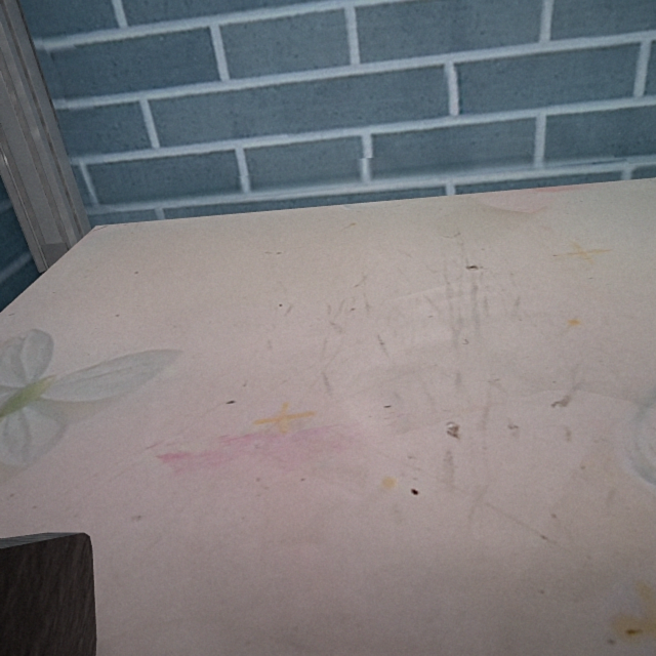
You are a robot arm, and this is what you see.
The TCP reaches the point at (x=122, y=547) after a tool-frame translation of 84 mm left, 51 mm down and 111 mm forward.
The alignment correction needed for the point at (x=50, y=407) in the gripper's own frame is 139 mm left and 25 mm down.
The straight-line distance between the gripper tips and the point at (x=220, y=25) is 413 mm.
